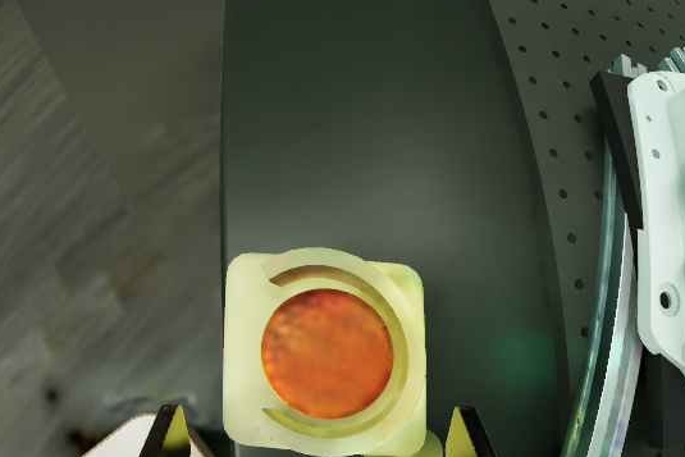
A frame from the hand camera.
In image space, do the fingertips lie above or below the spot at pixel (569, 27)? Below.
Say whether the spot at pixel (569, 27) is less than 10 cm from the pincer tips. No.
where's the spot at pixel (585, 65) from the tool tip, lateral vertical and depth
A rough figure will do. Right by 18 cm / up by 13 cm / forward by 16 cm.
